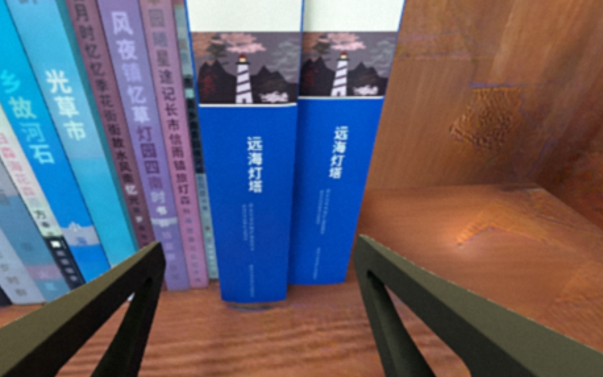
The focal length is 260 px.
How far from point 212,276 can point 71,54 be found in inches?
6.63

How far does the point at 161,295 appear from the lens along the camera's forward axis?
0.191 m

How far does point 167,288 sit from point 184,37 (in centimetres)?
17.5

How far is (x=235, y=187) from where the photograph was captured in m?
0.144

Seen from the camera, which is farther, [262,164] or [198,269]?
[198,269]

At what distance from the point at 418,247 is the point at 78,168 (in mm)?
281

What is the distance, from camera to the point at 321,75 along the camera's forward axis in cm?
13.7

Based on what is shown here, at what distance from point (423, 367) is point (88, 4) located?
0.622 ft

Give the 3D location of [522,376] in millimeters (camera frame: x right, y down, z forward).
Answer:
(36, 32, 51)

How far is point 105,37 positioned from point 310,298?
0.207m

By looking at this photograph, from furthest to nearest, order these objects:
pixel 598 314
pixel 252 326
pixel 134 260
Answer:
pixel 598 314
pixel 252 326
pixel 134 260

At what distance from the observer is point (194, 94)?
0.438 ft

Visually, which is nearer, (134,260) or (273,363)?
(134,260)

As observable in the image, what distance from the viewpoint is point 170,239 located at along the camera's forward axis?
16.8cm

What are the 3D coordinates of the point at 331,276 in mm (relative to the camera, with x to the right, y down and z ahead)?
(20, 70, 215)

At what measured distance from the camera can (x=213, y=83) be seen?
0.115m

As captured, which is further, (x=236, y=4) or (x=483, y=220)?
(x=483, y=220)

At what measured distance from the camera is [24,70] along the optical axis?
0.327ft

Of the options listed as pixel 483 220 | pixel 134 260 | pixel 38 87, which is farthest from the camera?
pixel 483 220

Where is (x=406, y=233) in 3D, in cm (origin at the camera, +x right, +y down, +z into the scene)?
(10.1, 4.6, 28.8)

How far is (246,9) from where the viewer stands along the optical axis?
0.104m

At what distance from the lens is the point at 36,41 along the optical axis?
0.317 ft

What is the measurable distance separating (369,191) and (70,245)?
12.36 inches
